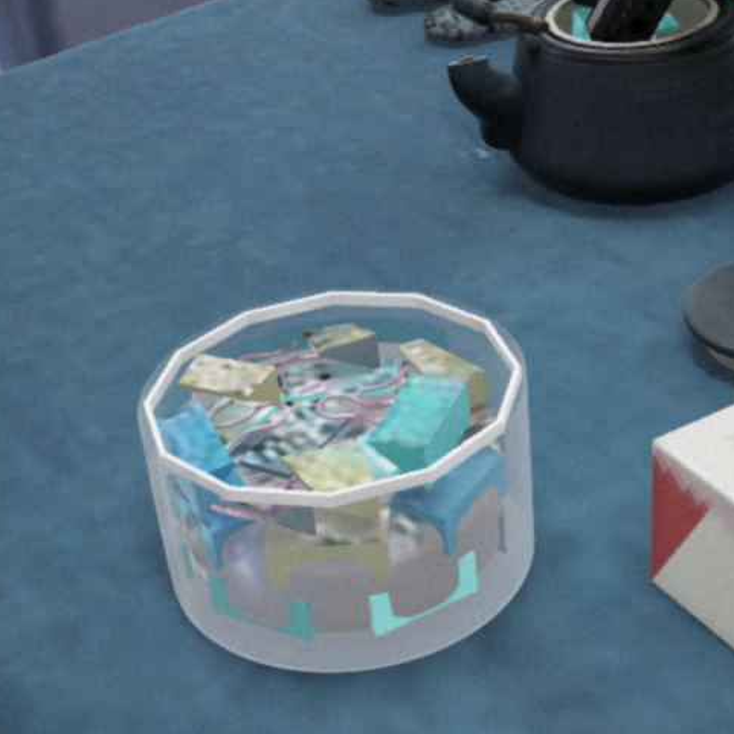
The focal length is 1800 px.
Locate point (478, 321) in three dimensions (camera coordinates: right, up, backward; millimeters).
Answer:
(29, 12, -471)

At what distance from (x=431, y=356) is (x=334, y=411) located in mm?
30

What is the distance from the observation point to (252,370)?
0.469 meters

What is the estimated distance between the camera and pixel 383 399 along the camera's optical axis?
488 mm

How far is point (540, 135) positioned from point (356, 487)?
0.248 metres

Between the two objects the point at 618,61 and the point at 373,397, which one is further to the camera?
the point at 618,61

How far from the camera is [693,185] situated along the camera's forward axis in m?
0.619

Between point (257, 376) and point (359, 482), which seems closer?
point (359, 482)

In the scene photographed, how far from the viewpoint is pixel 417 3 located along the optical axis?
2.674ft

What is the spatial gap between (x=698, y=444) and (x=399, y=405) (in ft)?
0.240

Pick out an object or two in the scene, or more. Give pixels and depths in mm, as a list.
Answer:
- turquoise block (420, 429): 434 mm
- black teapot (699, 101): 608 mm

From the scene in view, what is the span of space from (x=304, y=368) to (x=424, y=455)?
0.274ft

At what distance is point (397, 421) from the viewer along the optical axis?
438mm

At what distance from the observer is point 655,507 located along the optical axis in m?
0.443

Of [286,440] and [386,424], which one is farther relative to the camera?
[286,440]

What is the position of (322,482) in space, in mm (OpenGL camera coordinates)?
(-11, -28, -428)

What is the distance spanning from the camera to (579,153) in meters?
0.618

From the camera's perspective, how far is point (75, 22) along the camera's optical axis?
994 mm
